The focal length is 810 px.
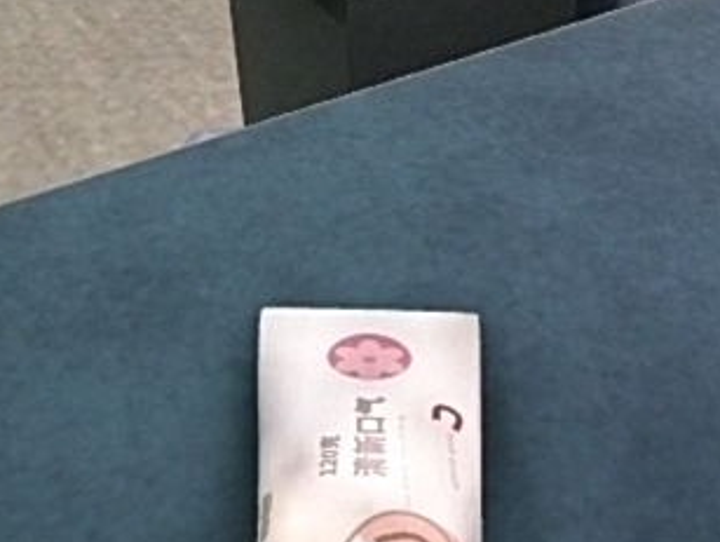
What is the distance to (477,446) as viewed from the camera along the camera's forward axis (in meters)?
0.174

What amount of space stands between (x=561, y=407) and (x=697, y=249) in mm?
73

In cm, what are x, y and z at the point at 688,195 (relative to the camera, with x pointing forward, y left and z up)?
(25.0, -10.1, 2.3)

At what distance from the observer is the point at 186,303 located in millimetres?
217

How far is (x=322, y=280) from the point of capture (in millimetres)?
224

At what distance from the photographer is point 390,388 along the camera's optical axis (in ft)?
0.598

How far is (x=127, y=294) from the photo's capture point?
0.722 ft

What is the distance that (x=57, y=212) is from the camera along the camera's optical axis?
245mm

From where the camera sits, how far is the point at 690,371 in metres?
0.200

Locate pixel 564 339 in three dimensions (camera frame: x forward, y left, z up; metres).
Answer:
(0.208, -0.052, -0.017)

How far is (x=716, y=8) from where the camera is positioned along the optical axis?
0.340 m

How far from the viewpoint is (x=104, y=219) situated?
24.3 cm

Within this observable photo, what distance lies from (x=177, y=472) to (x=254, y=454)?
0.68 inches

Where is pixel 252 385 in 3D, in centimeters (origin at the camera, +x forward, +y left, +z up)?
(19.8, 2.6, -2.8)
